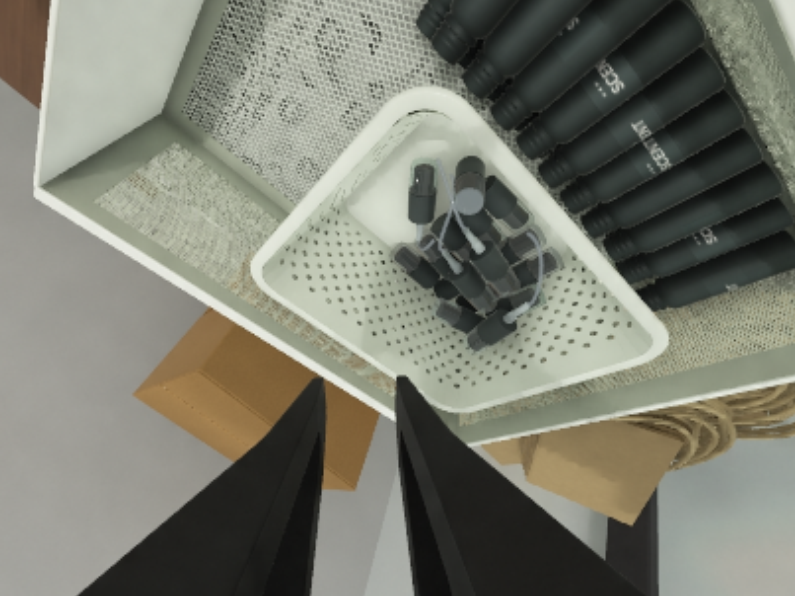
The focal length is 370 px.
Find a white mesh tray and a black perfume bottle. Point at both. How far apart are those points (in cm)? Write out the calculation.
White mesh tray: pixel (115, 93), depth ≈ 20.5 cm
Black perfume bottle: pixel (736, 273), depth ≈ 21.2 cm
Gap in the image plane ≈ 36.4 cm
Depth gap = 21.2 - 20.5 = 0.7 cm
Straight-line distance = √(gap in the image plane² + depth gap²) = √(36.4² + 0.7²) = 36.4 cm
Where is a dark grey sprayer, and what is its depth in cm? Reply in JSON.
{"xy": [458, 275], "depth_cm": 27.5}
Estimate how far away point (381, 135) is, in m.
0.16
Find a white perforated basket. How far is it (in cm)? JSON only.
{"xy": [425, 125], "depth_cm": 24.0}
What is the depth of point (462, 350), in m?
0.33
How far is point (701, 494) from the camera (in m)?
0.55
